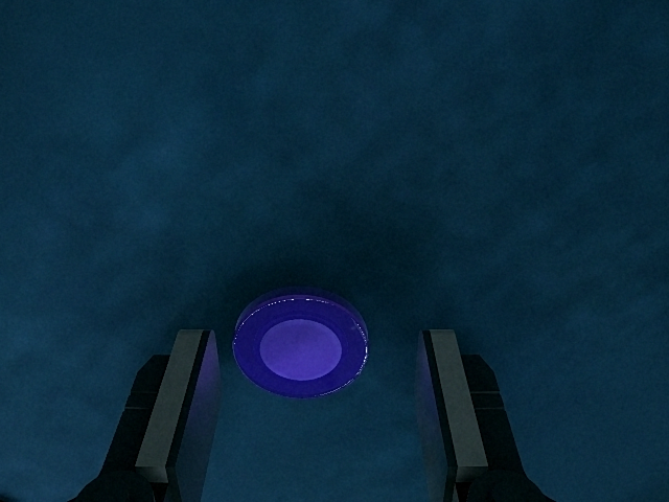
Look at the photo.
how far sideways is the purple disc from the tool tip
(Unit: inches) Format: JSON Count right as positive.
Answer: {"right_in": -0.3}
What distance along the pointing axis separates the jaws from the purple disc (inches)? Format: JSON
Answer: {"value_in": 0.2}
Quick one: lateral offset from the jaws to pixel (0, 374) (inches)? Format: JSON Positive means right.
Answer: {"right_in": -3.0}
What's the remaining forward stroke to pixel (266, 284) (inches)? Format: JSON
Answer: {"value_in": 0.5}
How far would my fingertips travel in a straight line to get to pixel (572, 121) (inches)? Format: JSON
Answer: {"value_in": 2.8}
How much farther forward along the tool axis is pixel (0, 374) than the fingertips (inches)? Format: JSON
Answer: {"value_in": 0.5}
